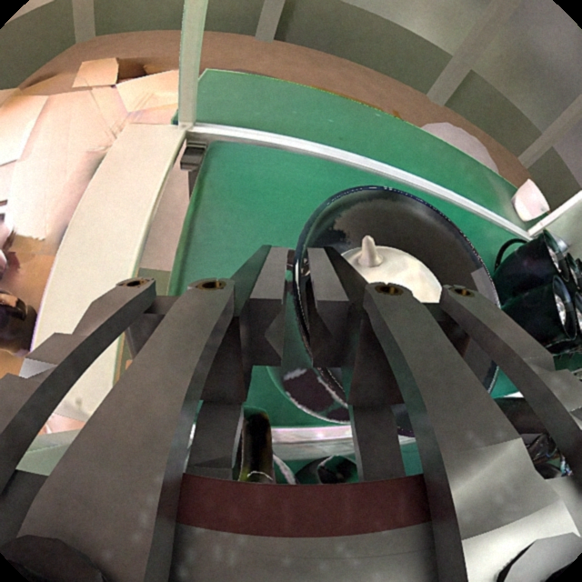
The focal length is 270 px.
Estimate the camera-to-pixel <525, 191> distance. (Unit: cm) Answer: 70.2
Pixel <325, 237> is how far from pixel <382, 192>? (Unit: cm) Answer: 4.2
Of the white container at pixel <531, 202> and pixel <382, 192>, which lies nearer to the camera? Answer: pixel <382, 192>
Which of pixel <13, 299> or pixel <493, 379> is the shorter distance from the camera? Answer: pixel <493, 379>
